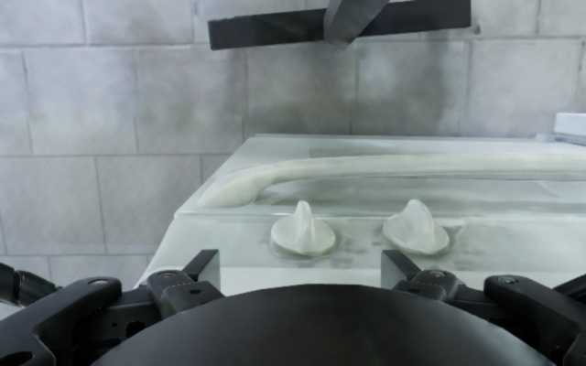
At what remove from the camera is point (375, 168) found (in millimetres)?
367

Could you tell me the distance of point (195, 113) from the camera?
1.122 m

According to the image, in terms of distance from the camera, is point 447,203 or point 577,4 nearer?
point 447,203

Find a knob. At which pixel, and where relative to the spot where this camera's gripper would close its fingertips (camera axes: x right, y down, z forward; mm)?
(292,236), offset (-3, 2, 118)

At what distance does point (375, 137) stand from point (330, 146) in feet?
0.962

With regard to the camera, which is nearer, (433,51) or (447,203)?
(447,203)

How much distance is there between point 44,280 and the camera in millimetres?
134

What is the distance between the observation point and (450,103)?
1111 millimetres

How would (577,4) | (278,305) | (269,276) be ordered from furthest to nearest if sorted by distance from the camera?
(577,4) → (269,276) → (278,305)

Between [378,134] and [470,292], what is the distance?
3.423ft

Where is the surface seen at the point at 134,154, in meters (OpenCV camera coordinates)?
(-0.463, -0.084, 1.147)

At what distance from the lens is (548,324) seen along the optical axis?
0.092 metres

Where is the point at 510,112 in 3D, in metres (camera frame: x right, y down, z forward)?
(0.617, -0.201, 1.115)

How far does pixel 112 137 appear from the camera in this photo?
113.7 centimetres

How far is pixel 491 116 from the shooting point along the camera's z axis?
3.668ft

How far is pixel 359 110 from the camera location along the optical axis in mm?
1117

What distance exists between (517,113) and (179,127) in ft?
3.162

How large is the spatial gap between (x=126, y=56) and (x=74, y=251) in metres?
0.612
